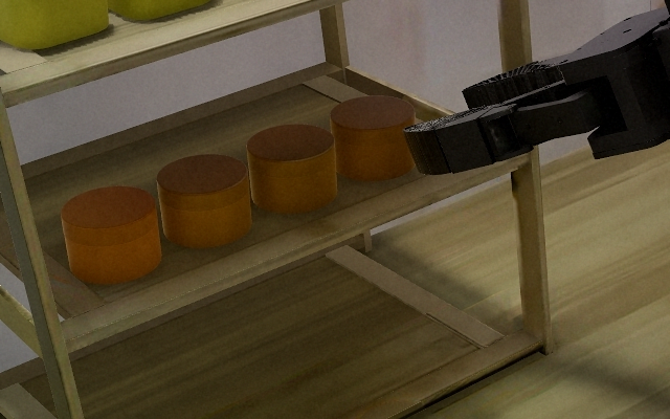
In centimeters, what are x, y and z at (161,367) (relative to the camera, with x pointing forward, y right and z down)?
(101.8, -11.3, 10.3)

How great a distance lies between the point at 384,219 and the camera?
905mm

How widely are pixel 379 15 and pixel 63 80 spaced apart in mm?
426

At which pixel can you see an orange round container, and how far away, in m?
(309, 192), 0.905 m

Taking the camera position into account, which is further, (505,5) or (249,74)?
(249,74)

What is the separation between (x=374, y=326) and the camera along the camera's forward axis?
1.044 metres

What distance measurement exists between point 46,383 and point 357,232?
0.251 m

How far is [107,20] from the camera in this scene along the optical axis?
2.676 ft

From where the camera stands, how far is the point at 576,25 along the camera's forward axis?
1.276 meters

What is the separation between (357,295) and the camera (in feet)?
3.548

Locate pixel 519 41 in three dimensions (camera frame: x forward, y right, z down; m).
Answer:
(0.933, 0.111, -0.101)

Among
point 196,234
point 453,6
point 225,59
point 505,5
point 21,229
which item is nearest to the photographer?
point 21,229

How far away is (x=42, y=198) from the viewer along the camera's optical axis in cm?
95.2

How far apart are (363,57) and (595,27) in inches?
9.56

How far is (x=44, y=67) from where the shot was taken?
30.26 inches

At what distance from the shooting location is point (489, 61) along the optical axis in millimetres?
1219

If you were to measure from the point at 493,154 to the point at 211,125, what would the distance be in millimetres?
264

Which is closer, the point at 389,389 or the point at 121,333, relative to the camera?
the point at 389,389
